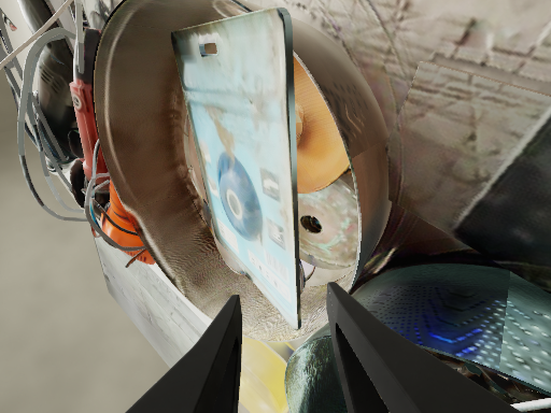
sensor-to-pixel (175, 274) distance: 0.329 meters
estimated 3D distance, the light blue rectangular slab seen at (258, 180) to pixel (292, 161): 0.045 meters
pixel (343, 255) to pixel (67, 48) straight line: 0.465 meters
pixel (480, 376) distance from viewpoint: 0.211 meters
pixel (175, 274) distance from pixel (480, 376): 0.304 meters
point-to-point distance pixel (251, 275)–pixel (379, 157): 0.156 meters
